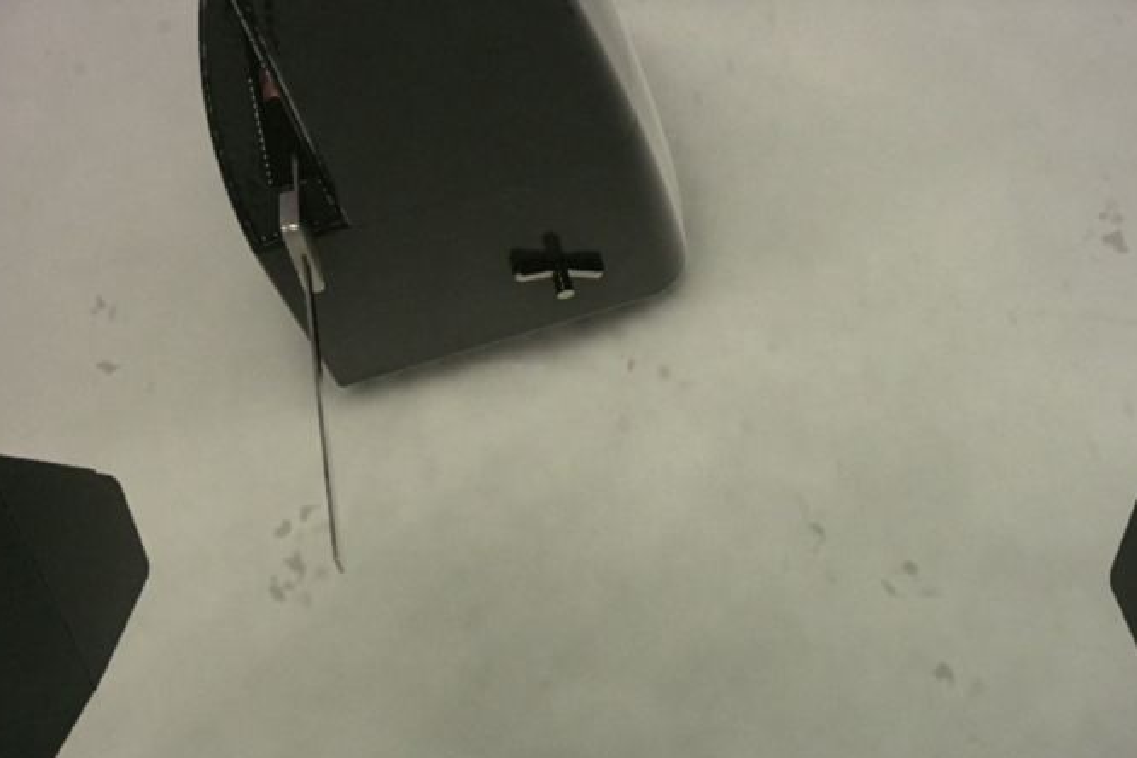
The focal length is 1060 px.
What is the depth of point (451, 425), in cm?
27.8
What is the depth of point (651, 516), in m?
0.265
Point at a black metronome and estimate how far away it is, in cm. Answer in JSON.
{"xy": [355, 176], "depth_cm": 20.9}
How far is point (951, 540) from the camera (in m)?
0.257
